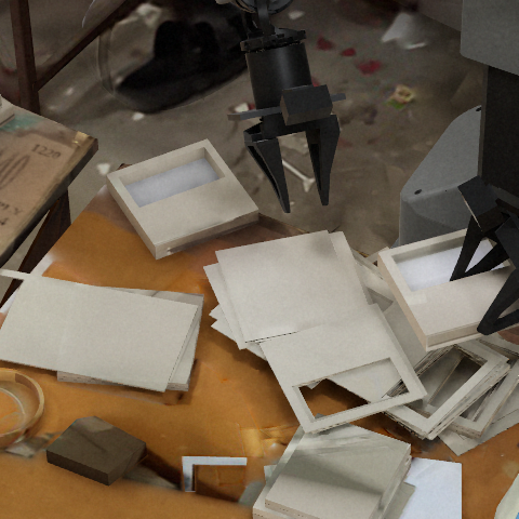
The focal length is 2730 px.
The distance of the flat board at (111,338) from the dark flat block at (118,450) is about 0.5 ft.
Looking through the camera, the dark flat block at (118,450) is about 8.4 ft away.
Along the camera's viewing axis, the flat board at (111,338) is 8.8 ft out.
